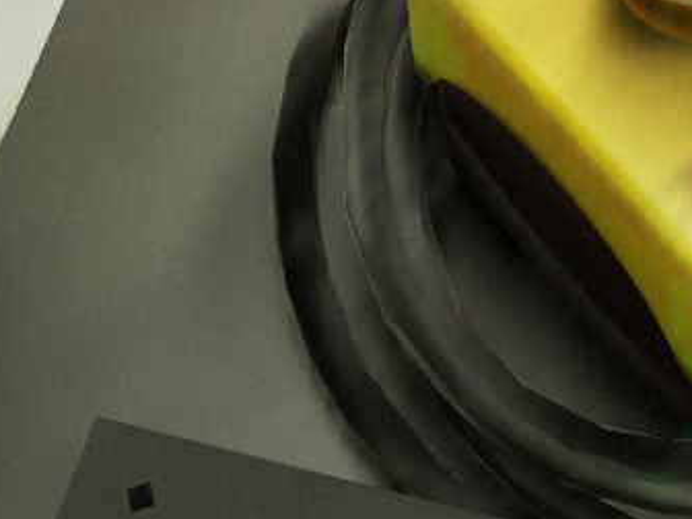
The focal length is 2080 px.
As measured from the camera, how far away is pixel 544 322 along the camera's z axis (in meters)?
0.351

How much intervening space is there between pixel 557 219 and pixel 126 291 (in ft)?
0.264

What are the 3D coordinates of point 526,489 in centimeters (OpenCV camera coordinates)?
(2.8, 3.5, 32.0)

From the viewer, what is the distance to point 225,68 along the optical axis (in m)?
0.384

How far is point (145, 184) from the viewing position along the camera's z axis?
374 mm

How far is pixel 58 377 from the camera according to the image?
358 mm

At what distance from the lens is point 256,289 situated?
1.185 feet

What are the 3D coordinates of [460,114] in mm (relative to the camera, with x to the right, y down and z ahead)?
(19, -24, 343)

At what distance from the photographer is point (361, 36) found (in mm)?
355

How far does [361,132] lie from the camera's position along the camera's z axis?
13.59 inches

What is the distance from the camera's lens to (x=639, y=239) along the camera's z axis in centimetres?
29.3

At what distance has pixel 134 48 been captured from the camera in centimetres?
38.8

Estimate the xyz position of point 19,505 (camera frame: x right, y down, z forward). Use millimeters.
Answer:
(-55, 41, 347)
